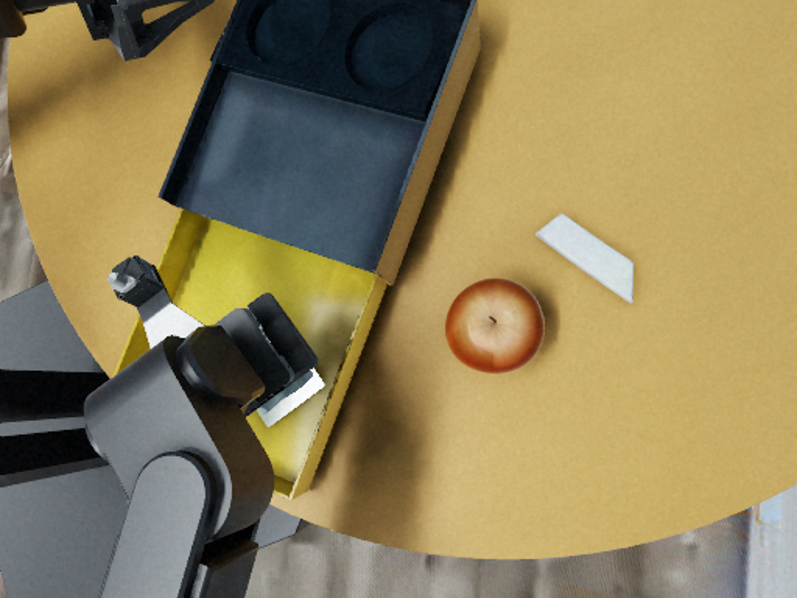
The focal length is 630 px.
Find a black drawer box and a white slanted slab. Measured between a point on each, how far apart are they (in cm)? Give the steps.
Black drawer box: pixel (299, 78), depth ≈ 54.1 cm
White slanted slab: pixel (576, 243), depth ≈ 55.6 cm
Offset in the image plane ≈ 27.9 cm
Depth offset = 55.6 − 54.1 = 1.5 cm
Distance = √(offset in the image plane² + depth offset²) = √(27.9² + 1.5²) = 27.9 cm
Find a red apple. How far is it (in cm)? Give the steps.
Pixel: (483, 337)
Opposite edges: (445, 325), (544, 325)
Apparent size = 544 − 445 = 99 px
Physical size ≈ 7.9 cm
Depth = focal length × physical size ÷ apparent size = 630 × 7.9 ÷ 99 = 50.3 cm
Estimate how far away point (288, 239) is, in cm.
54.3
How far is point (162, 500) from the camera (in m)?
0.317
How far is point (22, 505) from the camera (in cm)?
115.2
